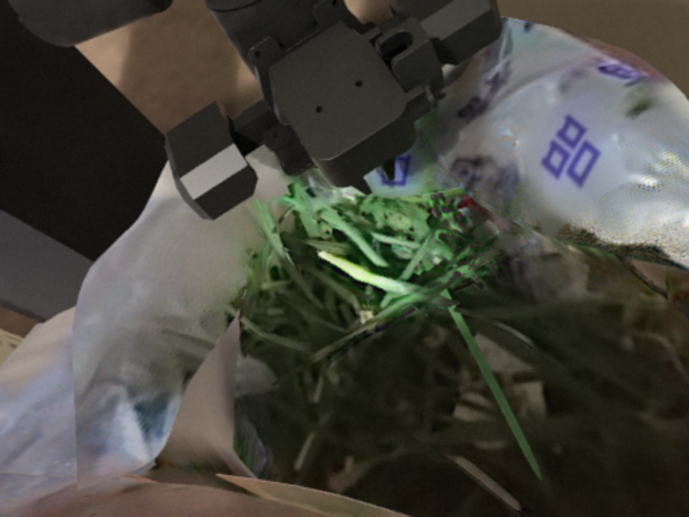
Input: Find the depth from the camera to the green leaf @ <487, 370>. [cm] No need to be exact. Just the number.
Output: 39
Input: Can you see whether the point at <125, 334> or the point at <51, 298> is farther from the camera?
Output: point at <51, 298>
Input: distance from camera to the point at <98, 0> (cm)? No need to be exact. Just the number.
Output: 25
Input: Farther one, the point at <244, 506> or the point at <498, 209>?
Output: point at <498, 209>
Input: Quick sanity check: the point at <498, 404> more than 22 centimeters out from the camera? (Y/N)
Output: Y
